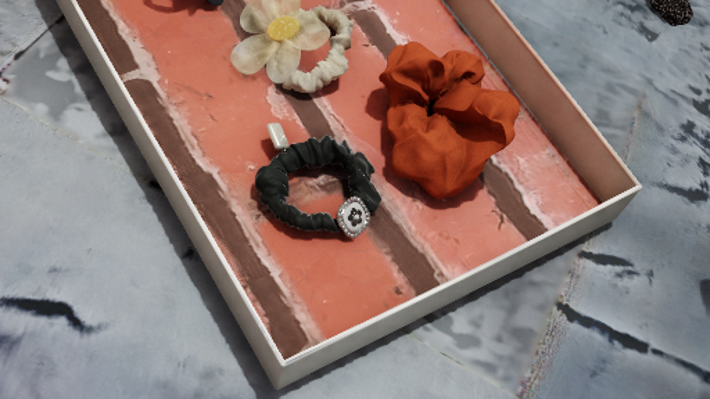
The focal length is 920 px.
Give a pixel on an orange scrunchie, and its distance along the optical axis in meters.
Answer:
(447,148), 0.512 meters

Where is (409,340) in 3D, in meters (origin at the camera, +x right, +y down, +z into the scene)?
(0.029, 0.075, 0.491)

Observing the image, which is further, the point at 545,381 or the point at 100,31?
the point at 100,31

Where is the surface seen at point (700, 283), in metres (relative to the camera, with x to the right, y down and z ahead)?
(0.205, 0.050, 0.544)

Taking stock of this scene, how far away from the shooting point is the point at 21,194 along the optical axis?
49.1cm

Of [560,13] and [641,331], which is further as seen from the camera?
[560,13]

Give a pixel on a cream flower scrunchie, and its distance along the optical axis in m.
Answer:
(272,49), 0.560 m

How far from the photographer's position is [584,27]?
646 mm

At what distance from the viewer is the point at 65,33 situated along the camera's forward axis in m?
0.56

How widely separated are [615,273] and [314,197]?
0.18 m

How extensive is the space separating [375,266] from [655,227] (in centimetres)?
18.2

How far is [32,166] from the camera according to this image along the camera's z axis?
502 mm

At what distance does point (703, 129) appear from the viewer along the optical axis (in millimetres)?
611

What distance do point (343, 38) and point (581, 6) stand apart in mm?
201

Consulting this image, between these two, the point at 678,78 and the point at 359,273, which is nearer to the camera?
the point at 359,273

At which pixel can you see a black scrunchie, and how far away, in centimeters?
(357, 222), 50.9 centimeters

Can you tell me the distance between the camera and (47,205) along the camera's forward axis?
49.0 centimetres

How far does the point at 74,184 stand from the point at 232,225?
88mm

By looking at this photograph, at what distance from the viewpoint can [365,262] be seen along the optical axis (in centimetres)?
50.6

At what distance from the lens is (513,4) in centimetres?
64.5
